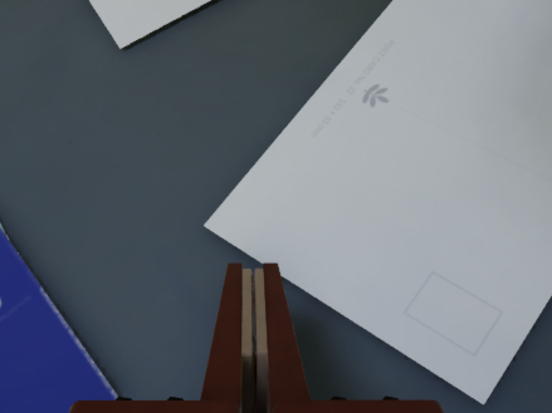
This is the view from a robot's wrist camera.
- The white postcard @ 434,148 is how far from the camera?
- Approximately 229 mm
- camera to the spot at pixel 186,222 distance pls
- Approximately 229 mm
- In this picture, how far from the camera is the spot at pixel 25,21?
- Approximately 281 mm
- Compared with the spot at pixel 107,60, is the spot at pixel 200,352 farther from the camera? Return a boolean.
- False
